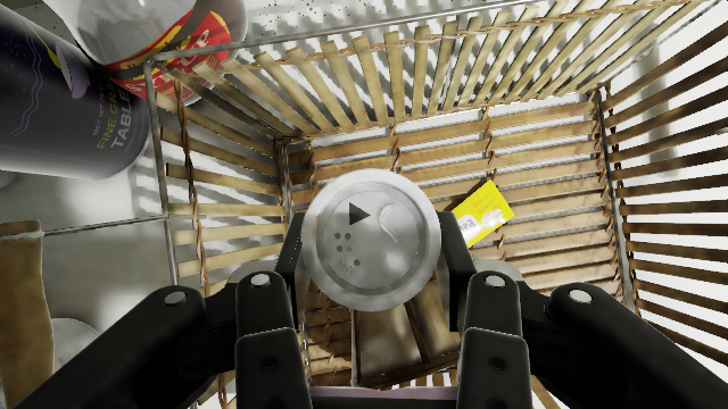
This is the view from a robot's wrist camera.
[INFO] estimated depth of the small container at (386, 256): 122 mm
[INFO] estimated depth of the spot at pixel (664, 28): 245 mm
[INFO] depth at the yellow packet at (473, 226): 293 mm
[INFO] the spot at pixel (618, 327) z distance from camera: 86 mm
[INFO] true distance the small container at (386, 256) to the yellow packet at (473, 226): 185 mm
[INFO] the spot at pixel (108, 166) depth estimate: 284 mm
